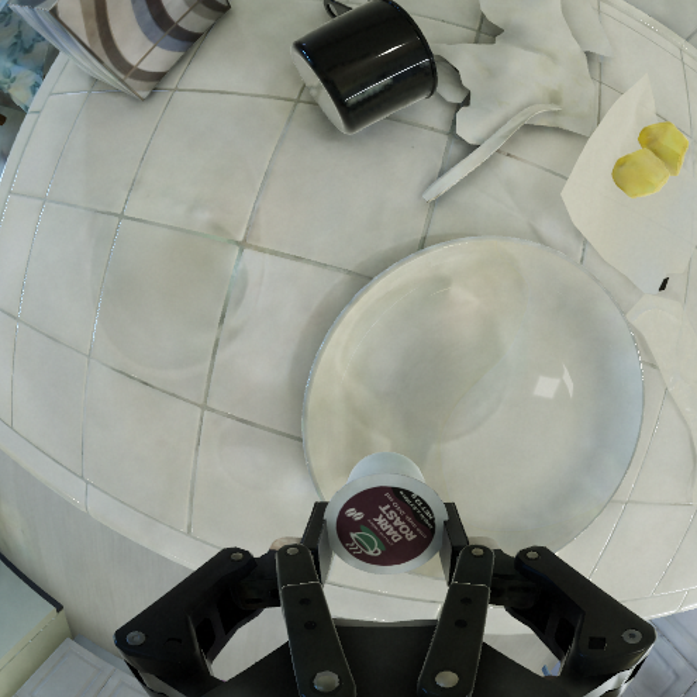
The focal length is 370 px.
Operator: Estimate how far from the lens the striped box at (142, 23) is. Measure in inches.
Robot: about 6.4 inches
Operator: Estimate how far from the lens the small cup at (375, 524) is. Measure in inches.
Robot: about 5.4 inches
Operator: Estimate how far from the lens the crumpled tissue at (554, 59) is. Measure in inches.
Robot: about 7.1 inches
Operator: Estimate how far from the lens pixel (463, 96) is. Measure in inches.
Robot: about 8.1 inches
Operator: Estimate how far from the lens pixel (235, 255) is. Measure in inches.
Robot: about 9.0 inches
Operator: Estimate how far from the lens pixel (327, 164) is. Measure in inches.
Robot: about 8.7 inches
